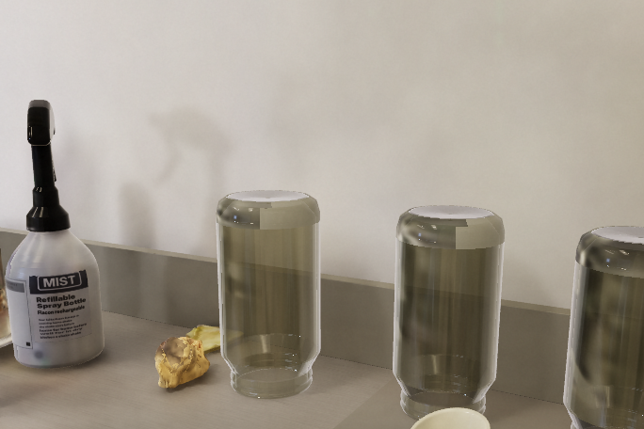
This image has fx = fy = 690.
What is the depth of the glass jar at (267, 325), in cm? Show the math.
Actual size ≈ 22.4 cm
Edge pixels: (267, 190), (267, 399)
Apparent size = 399 - 190 = 209 px
Distance = focal length × actual size / apparent size = 690 × 22.4 / 209 = 74.0 cm
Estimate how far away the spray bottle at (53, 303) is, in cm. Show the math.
Actual size ≈ 15.9 cm
Edge pixels: (48, 231), (58, 367)
Apparent size = √((58 - 48)² + (367 - 231)²) = 136 px
Distance = focal length × actual size / apparent size = 690 × 15.9 / 136 = 80.7 cm
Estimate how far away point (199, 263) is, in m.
0.93
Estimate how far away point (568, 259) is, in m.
0.72
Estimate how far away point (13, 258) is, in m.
0.80
